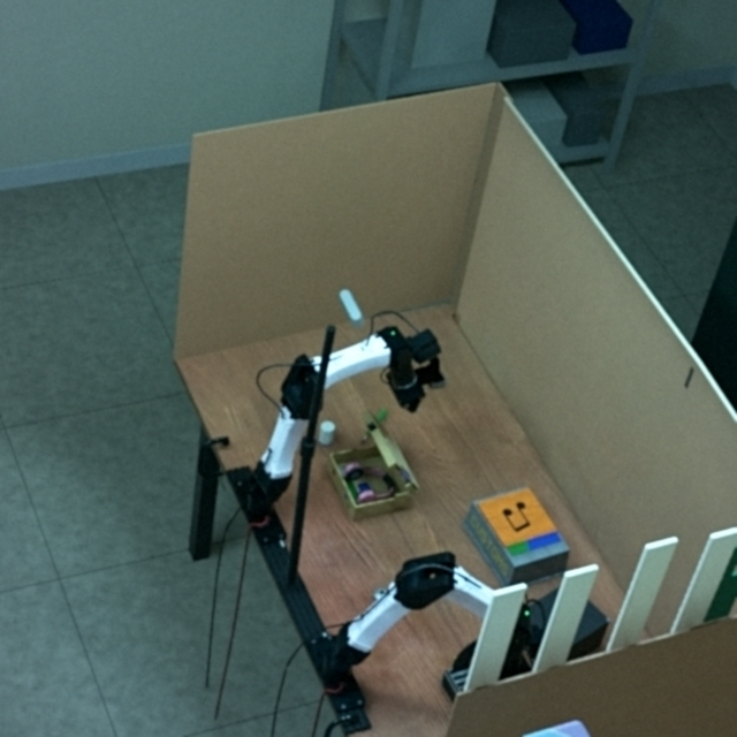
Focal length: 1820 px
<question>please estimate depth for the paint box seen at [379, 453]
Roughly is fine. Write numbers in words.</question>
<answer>Fifteen feet.</answer>
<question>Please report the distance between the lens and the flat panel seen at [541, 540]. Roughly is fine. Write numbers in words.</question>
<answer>Fourteen feet.</answer>
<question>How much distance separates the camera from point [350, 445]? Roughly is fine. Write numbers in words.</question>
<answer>Fifteen feet.</answer>
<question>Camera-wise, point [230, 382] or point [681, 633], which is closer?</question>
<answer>Point [681, 633].</answer>
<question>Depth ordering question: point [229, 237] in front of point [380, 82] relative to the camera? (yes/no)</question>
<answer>Yes.</answer>
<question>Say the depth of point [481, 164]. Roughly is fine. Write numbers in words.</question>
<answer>Sixteen feet.</answer>
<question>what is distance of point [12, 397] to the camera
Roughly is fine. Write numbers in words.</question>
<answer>Eighteen feet.</answer>
